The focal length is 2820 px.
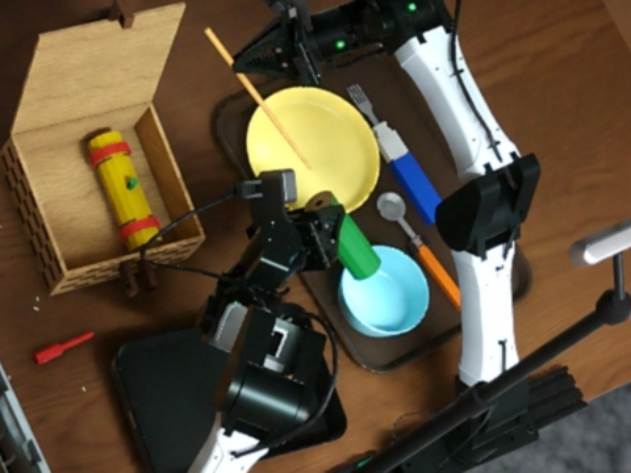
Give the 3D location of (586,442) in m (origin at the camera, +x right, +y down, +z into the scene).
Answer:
(0.437, 0.332, 4.552)

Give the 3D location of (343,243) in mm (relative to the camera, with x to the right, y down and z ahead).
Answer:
(35, 9, 3488)

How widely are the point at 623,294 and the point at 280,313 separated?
90.2cm

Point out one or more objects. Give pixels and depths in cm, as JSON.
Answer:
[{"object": "green cylinder", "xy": [352, 251], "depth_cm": 349.7}, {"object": "spoon", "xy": [385, 201], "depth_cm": 367.6}, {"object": "fork", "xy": [395, 145], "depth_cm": 370.3}]

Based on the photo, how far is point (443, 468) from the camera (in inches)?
138.59

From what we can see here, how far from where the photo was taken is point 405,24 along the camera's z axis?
3262 millimetres

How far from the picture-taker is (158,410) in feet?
11.33

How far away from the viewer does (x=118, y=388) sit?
3.43 meters

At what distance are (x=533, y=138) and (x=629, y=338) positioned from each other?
300mm

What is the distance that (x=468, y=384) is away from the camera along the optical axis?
3429mm

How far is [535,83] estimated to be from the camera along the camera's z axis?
3842 mm

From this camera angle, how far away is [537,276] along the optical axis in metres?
3.73

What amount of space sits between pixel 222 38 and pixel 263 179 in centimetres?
34.3

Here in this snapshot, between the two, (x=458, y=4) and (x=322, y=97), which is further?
(x=322, y=97)

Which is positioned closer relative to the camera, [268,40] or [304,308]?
[268,40]

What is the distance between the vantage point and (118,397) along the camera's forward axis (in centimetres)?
344.4

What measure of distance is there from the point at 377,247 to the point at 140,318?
325mm

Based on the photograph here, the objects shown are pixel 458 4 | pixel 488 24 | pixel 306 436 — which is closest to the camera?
pixel 458 4
